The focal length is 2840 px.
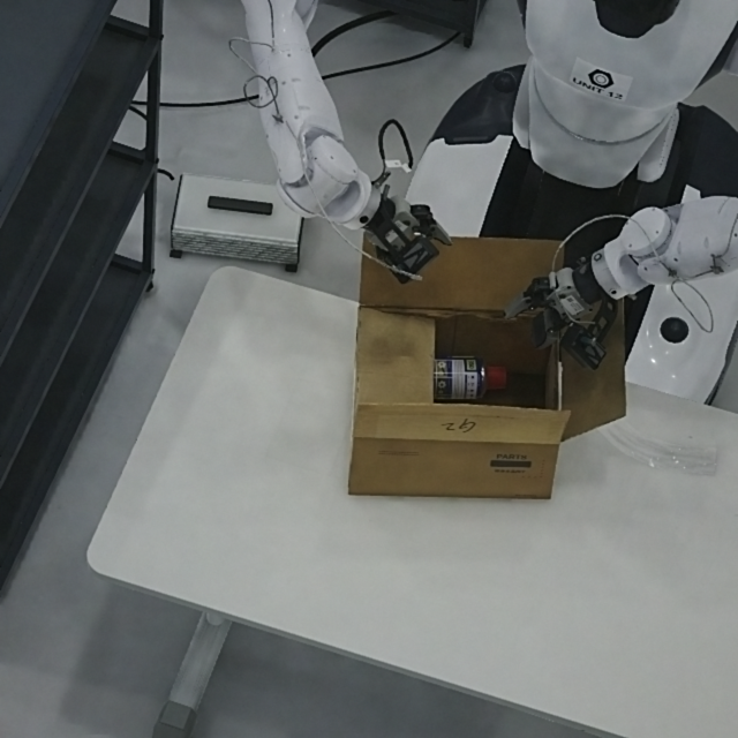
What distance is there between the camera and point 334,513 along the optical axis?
14.015 feet

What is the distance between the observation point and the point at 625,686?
4131 mm

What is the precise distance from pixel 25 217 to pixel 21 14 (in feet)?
1.185

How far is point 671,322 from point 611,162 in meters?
0.466

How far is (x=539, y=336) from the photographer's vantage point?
417.2 cm

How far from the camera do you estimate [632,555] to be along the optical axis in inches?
167.58

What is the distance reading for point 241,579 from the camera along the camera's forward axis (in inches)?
165.34

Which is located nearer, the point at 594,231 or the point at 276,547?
the point at 276,547

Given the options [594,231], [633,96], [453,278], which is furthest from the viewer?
[594,231]

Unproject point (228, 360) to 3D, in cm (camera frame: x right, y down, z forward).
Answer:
(-21.8, -1.3, 441.9)

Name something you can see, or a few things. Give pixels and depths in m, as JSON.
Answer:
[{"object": "white box", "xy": [210, 211], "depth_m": 5.205}, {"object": "clear plastic strip", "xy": [675, 454], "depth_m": 4.357}]

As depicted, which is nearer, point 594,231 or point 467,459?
point 467,459

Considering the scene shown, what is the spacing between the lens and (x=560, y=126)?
434.2 cm

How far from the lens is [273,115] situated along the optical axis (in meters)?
3.971

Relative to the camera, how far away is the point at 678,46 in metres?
3.948

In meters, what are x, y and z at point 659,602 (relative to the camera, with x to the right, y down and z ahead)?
(0.431, 0.347, 4.213)

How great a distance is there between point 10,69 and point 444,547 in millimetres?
953

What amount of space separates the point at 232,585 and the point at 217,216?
1.174 m
